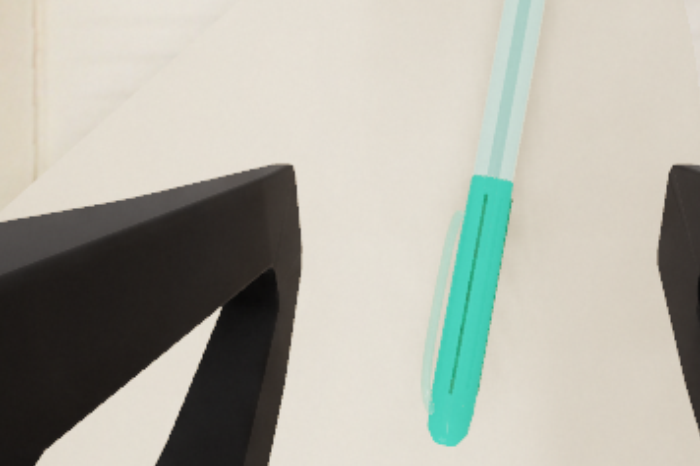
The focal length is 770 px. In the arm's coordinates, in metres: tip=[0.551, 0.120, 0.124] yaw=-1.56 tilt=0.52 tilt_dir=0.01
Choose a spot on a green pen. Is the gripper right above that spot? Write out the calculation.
Green pen: pixel (465, 366)
Going straight down, the gripper lands at: (462, 211)
Offset right in the picture ≈ 0.001 m
Offset up in the picture ≈ -0.035 m
Picture right, in the arm's axes = (cos(yaw), sin(yaw)) = (cos(-1.56), sin(-1.56)) = (0.011, -1.000)
Picture up, in the arm's axes = (-sin(yaw), cos(yaw)) = (1.000, 0.011)
Move = offset right × picture right + offset up × picture up = 0.001 × (0.011, -1.000) + (-0.035) × (1.000, 0.011) = (-0.035, -0.001) m
Target = tip + move = (0.551, 0.120) + (-0.035, -0.001) = (0.516, 0.119) m
Distance to move = √((-0.035)² + (-0.001)²) = 0.035 m
Lined up (within 0.02 m)? 0.035 ≥ 0.02, so no
